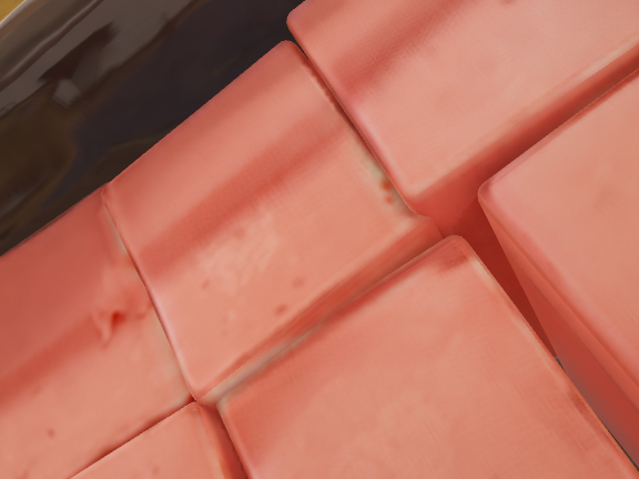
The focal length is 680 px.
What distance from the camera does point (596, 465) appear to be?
16.0cm

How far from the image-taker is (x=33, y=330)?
0.234m

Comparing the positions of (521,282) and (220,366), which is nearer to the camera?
(220,366)

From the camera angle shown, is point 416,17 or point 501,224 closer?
point 501,224

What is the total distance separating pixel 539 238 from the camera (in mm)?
167

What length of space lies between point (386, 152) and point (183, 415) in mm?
95

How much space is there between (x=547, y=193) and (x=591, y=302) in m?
0.030

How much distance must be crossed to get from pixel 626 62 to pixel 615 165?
0.028 metres

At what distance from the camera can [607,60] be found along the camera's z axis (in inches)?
6.74

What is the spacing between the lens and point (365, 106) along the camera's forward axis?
198 mm

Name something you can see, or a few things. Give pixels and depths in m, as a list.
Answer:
- pink block [259, 221]: 0.208 m

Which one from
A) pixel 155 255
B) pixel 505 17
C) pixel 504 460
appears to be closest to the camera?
pixel 504 460

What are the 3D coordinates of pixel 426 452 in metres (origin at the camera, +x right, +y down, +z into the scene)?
(0.027, 0.054, 0.173)

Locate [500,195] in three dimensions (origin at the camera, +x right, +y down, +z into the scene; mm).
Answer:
(46, -11, 176)

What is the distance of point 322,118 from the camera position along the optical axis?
213 mm

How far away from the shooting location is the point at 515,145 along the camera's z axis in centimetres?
18.0

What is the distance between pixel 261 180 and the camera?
21.3 cm

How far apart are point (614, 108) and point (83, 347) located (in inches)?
6.86
